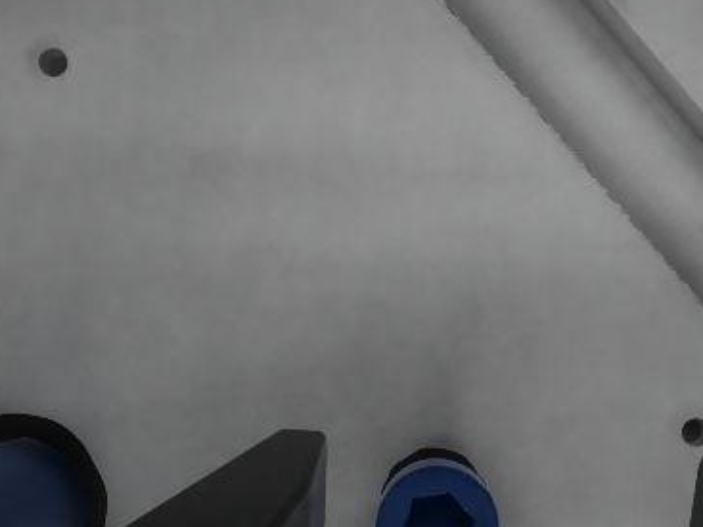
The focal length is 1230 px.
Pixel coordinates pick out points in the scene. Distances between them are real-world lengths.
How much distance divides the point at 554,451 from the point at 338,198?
3.9 cm

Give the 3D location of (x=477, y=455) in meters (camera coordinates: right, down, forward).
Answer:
(0.015, 0.023, 0.144)

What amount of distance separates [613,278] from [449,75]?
0.102 ft

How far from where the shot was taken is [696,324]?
0.14m

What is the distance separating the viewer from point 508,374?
14.4cm

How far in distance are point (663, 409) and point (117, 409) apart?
64 millimetres

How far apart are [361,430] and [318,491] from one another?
0.04 meters

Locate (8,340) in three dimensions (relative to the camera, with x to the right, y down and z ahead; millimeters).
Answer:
(-40, 9, 148)

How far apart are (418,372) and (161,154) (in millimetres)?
40

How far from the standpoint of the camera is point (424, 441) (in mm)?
145

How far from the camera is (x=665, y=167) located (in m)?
0.15

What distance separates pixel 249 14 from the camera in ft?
0.49

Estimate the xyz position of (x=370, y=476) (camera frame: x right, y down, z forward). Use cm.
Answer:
(0.2, 2.5, 14.5)

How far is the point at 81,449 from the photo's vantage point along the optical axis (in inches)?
5.77

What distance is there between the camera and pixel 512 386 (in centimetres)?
14.4

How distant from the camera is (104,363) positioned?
0.482 feet

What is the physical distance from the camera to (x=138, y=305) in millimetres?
147

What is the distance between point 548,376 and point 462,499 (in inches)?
0.96
